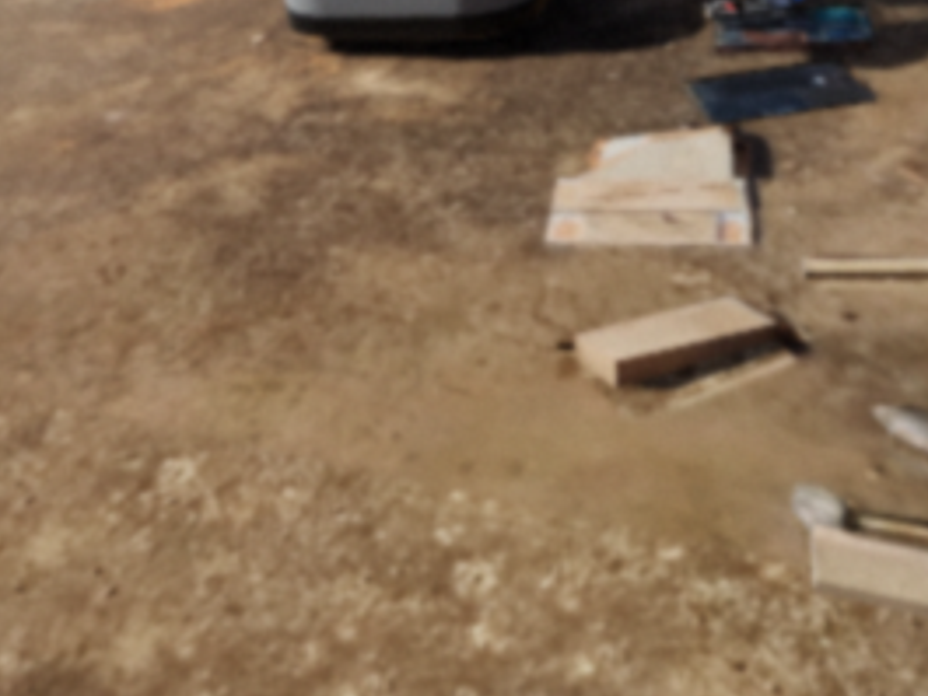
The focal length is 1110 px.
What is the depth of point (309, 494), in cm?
136.8
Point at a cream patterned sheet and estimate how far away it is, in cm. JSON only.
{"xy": [663, 229], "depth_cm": 176.3}
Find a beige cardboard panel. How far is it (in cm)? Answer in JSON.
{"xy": [572, 194], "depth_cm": 188.2}
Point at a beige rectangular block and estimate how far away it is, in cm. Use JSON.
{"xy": [646, 334], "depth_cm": 148.8}
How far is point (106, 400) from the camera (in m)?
1.577
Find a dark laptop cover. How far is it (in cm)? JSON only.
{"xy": [761, 92], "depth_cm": 212.2}
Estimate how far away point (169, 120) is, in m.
2.358
